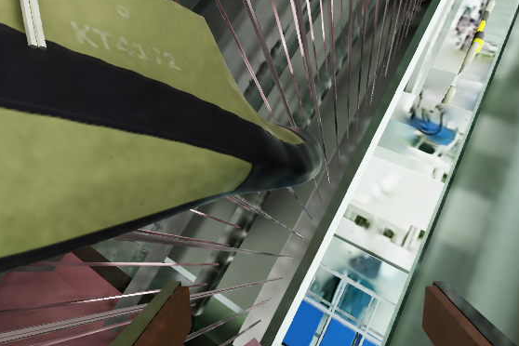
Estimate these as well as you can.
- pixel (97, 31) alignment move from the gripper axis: left by 7.1 cm / up by 8.9 cm
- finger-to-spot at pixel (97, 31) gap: 11.5 cm
